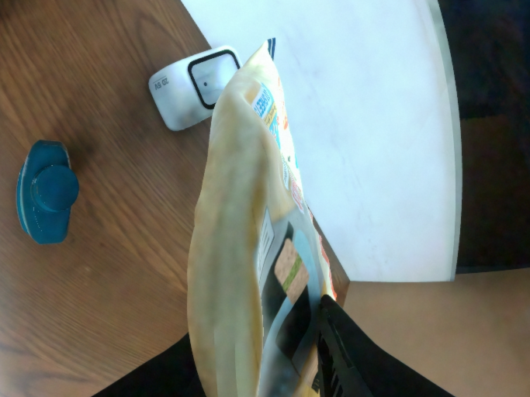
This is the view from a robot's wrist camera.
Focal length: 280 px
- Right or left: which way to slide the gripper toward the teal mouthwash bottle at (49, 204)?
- It's left for the teal mouthwash bottle at (49, 204).
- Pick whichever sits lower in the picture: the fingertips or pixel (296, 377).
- In the picture, pixel (296, 377) appears lower than the fingertips.
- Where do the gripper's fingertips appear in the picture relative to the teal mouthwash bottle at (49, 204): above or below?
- The gripper's fingertips appear below the teal mouthwash bottle at (49, 204) in the picture.
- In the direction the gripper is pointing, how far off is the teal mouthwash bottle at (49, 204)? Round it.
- Close to 3cm.
